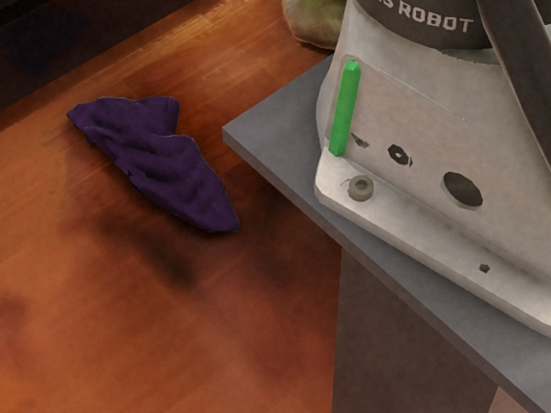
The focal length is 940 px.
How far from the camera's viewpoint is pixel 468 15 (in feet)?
1.302

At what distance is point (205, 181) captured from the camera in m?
1.045

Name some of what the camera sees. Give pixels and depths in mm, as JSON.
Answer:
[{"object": "purple cloth", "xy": [129, 141], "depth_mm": 1070}]

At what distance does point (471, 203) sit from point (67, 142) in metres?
0.706

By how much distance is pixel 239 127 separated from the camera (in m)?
0.531

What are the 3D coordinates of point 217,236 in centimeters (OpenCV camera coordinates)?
(-6.3, 3.3, 102.0)

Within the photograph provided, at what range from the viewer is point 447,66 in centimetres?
41.8

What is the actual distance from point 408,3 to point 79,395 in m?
0.627

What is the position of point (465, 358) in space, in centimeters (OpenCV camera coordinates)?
(11.7, 9.4, 57.7)

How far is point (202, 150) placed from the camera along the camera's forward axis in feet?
3.585

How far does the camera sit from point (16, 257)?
1009 mm

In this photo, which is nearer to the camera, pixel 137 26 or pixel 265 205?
pixel 265 205

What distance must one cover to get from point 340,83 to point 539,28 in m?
0.115

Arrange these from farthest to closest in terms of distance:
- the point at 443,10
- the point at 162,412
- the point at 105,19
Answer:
the point at 105,19
the point at 162,412
the point at 443,10

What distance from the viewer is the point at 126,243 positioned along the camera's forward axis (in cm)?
101.7

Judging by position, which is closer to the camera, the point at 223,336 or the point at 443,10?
the point at 443,10

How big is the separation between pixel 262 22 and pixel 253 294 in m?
0.413

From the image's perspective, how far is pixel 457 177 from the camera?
19.94 inches
